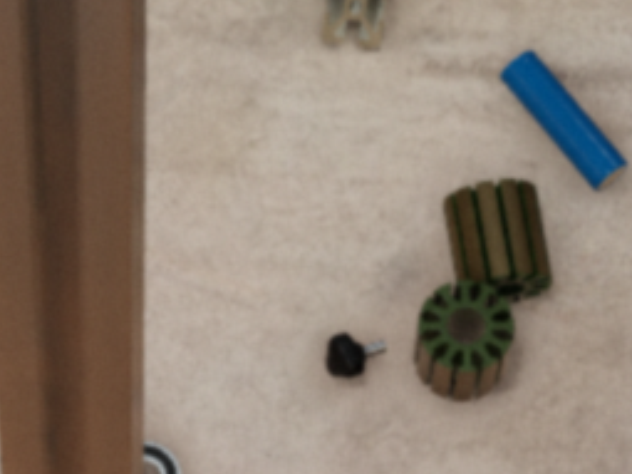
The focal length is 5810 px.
I'd like the distance from the camera to the slotted cylinder seen at <487, 341>. [m]
2.40 m
Any idea how far the slotted cylinder seen at <487, 341> is from the small black knob seen at <340, 361> (m)?
0.06 m
Which is closest to the camera between the small black knob seen at <340, 361> and the surface at <63, 160>?
the surface at <63, 160>
Checking: how far is the surface at <87, 415> from my camera right now (m)?
1.66 m
